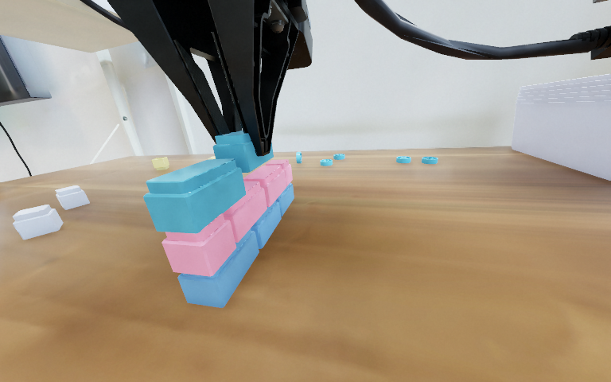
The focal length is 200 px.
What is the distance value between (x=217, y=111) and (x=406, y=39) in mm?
99

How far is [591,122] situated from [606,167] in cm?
4.6

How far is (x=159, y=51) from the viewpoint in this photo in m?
0.091

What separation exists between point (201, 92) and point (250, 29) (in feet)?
0.129

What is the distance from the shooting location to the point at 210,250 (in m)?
0.081

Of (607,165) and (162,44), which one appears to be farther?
(607,165)

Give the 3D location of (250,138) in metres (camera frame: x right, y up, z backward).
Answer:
(-0.032, 0.030, -0.116)

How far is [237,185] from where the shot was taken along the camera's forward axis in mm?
103

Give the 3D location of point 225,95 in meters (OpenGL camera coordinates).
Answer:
(-0.052, 0.062, -0.130)

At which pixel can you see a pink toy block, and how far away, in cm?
[273,177], 15.0 cm

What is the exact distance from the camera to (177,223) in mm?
77

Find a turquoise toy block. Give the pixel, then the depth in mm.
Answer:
[208,186], 82 mm

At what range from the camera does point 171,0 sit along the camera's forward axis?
0.290ft

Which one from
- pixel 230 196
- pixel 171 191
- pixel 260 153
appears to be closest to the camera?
pixel 171 191

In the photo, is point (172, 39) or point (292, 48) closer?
point (172, 39)

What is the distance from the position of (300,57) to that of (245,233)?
0.503 ft

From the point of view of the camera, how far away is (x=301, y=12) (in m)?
0.114

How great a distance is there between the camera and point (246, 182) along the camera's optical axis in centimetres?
13.0

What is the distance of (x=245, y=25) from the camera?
0.079 meters
